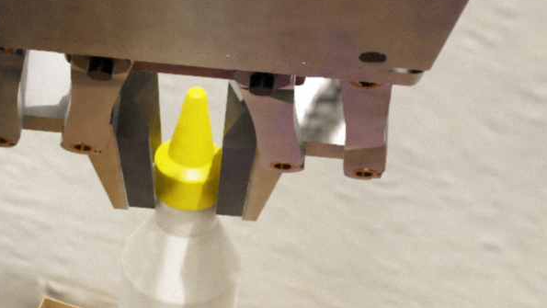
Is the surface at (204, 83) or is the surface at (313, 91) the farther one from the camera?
The surface at (204, 83).
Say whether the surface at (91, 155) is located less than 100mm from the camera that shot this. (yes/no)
No.
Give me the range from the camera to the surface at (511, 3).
About 344mm.
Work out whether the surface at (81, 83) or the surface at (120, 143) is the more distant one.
The surface at (120, 143).
